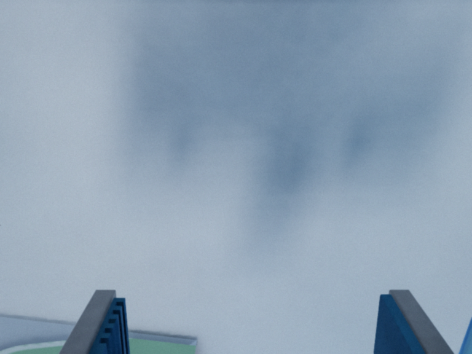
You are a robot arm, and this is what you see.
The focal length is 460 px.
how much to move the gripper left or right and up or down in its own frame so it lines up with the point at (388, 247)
right: 3.2 in, then down: 1.3 in

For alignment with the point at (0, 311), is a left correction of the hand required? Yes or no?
yes

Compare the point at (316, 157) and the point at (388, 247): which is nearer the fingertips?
the point at (316, 157)

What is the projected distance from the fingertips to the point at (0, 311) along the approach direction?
4.3 in

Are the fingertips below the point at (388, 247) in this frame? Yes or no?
yes

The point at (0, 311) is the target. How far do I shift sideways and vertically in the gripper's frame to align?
left: 5.5 in, then down: 2.8 in

